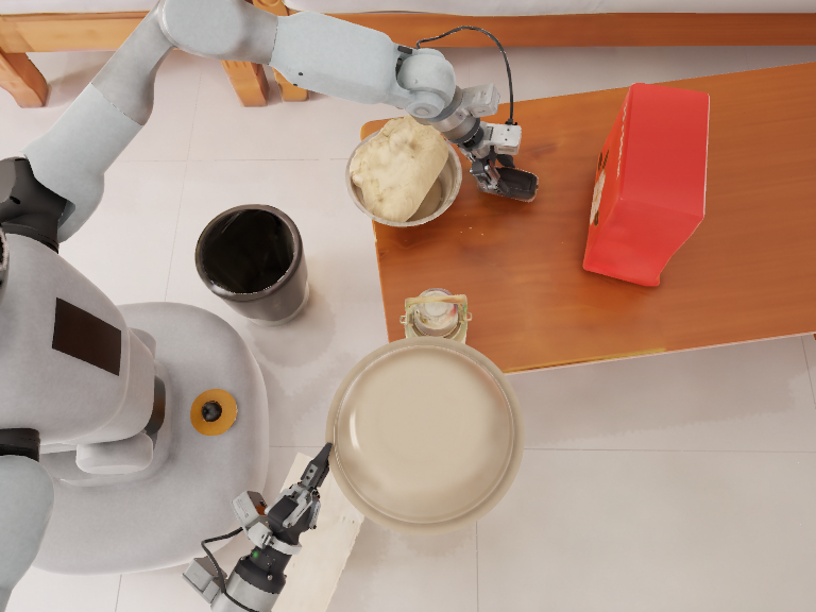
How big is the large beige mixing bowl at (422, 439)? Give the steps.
Real size ≈ 26.6 cm
Edges: (354, 506), (495, 365)
Size in pixels = √((495 - 354)² + (506 - 365)²) = 199 px
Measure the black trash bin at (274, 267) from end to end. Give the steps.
Real size ≈ 30.9 cm
Edges: (210, 221), (306, 301)
Size in pixels = √((306 - 210)² + (301 - 221)²) = 125 px
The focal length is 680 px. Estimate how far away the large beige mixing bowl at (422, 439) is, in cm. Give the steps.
Depth = focal length × real size / size in pixels = 680 × 26.6 / 199 = 90.9 cm
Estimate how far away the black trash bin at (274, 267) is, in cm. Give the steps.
Depth = focal length × real size / size in pixels = 680 × 30.9 / 125 = 168.1 cm
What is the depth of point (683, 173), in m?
1.05
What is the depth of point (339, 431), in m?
0.89
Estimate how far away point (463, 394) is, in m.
0.85
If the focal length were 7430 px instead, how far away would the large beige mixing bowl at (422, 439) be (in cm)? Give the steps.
Depth = focal length × real size / size in pixels = 7430 × 26.6 / 199 = 993.2 cm
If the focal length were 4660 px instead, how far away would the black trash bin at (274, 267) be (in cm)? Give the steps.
Depth = focal length × real size / size in pixels = 4660 × 30.9 / 125 = 1152.0 cm
